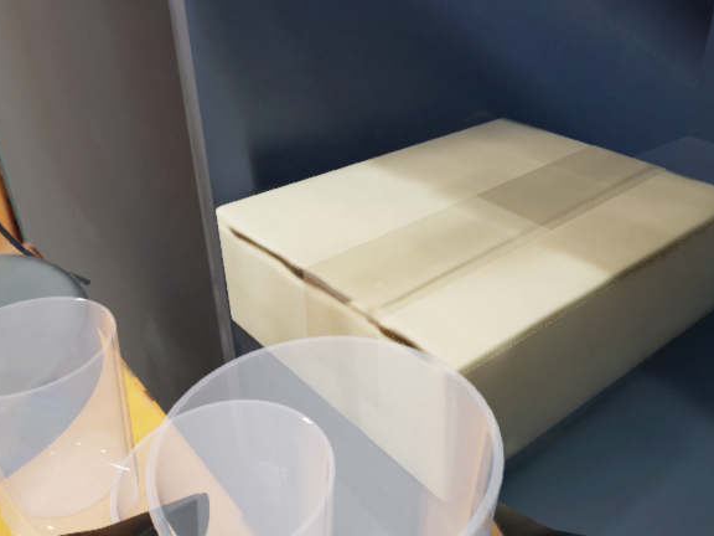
Prompt: Robot, how far are your fingertips from the black cord at (x=3, y=231) in cm? No need to be exact.
Response: 27 centimetres

